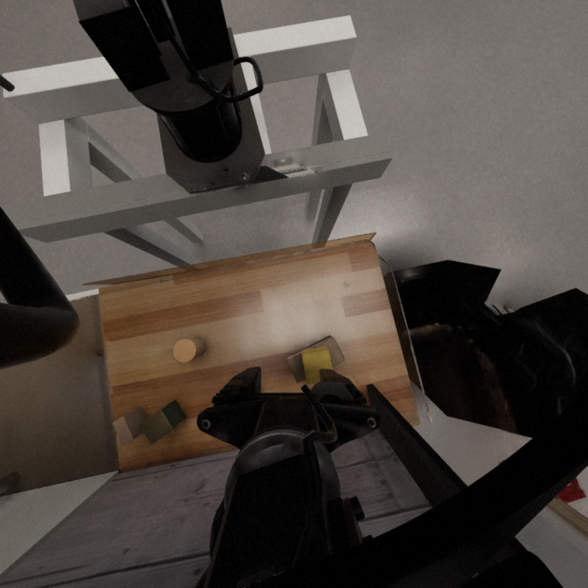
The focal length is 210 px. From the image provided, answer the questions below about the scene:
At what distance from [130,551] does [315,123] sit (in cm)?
67.3

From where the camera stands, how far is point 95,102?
0.316 metres

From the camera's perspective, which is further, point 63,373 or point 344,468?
point 63,373

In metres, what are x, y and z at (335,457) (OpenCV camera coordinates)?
(0.043, 0.170, 0.214)

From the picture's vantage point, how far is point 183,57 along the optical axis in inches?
7.19

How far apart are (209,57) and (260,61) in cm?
17.2

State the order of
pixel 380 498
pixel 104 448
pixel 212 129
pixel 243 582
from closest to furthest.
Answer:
pixel 243 582, pixel 380 498, pixel 212 129, pixel 104 448

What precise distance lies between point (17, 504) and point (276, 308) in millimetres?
372

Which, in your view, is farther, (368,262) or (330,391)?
(368,262)

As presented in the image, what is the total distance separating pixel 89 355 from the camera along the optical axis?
0.914 feet

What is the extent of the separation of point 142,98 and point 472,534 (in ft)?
1.030

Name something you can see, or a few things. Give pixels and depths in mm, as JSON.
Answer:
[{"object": "green block", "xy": [168, 416], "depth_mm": 245}, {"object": "small rectangular block", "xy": [125, 431], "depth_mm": 240}, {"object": "yellow block", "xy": [310, 357], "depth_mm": 205}, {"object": "beige cylinder", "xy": [197, 348], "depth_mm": 251}]

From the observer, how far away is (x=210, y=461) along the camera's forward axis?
25.0 cm

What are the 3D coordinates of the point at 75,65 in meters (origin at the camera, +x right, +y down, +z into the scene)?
(-0.313, -0.327, 0.295)

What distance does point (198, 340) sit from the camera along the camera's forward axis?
0.870 ft

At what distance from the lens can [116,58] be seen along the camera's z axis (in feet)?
0.571

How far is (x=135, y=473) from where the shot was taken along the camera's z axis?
0.255 meters

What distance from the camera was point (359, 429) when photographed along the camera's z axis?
0.115 metres
